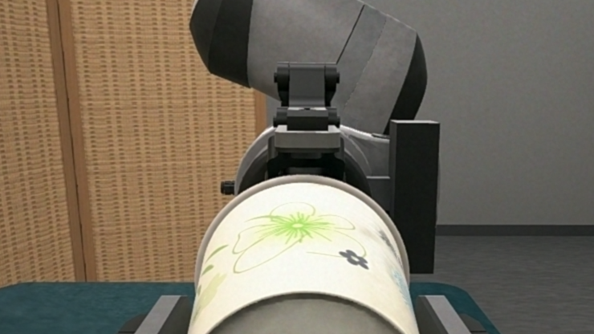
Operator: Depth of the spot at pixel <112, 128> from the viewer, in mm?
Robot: Approximately 1437 mm.
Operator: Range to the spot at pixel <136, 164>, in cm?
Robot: Approximately 146.7 cm.
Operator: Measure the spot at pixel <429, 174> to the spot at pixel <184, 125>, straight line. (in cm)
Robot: Approximately 122.6 cm.
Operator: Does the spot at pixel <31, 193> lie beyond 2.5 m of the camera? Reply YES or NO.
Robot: NO.
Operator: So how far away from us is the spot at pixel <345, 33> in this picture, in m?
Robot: Approximately 0.388 m.
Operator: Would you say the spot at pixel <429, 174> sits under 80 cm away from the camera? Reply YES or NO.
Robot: YES.
